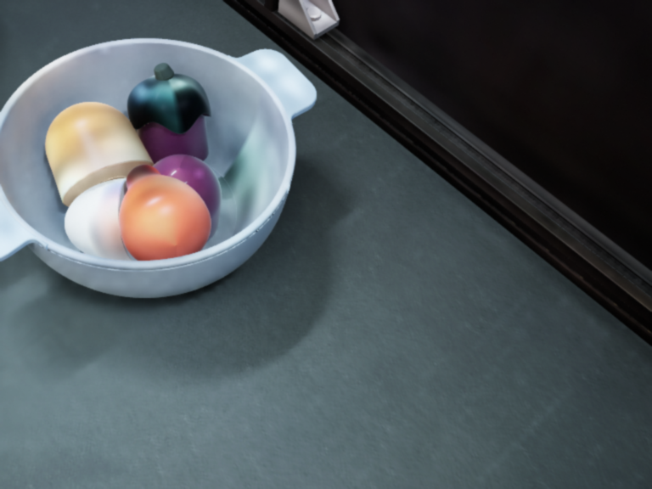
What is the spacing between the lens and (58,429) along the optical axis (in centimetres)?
27.7

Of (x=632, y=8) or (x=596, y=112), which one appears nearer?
(x=632, y=8)

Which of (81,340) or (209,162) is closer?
(81,340)

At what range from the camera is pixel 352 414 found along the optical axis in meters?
0.295

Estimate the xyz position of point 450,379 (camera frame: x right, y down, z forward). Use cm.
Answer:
(5.4, 5.8, 30.9)

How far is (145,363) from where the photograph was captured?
0.296 metres

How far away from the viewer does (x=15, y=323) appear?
0.298m

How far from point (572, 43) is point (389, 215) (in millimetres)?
113

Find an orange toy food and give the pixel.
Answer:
[168,203]

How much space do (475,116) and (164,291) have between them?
189 mm

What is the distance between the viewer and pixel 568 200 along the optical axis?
0.359m

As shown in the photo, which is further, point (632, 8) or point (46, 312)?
point (46, 312)

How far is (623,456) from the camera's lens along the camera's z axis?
0.300 metres

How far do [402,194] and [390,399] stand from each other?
109 millimetres

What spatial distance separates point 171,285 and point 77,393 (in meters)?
0.060

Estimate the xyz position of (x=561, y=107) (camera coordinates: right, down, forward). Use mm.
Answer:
(106, -62, 322)

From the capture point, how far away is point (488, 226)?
0.356m

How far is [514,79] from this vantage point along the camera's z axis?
333 mm
